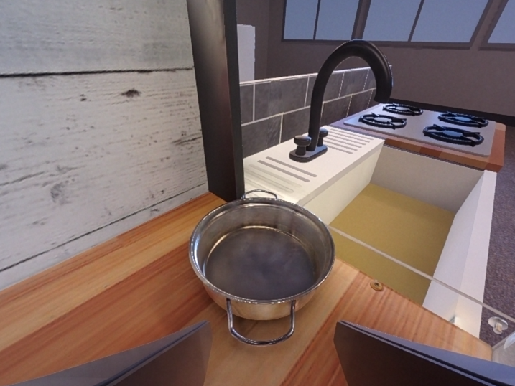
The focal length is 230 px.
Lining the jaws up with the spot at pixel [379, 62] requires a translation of 12 centimeters right and 13 centimeters up.
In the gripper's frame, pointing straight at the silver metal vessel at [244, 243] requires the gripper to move down.
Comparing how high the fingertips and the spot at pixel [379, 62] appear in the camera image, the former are lower.
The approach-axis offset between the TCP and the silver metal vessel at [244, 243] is 10 centimeters.
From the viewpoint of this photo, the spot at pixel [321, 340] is 13 centimeters away.
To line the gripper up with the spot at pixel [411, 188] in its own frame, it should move 27 centimeters right and 5 centimeters down.
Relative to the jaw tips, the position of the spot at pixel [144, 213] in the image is higher.
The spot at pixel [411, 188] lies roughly 43 centimeters from the fingertips.
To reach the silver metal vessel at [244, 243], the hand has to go left.
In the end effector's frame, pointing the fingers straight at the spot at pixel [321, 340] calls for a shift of 3 centimeters right and 4 centimeters down.
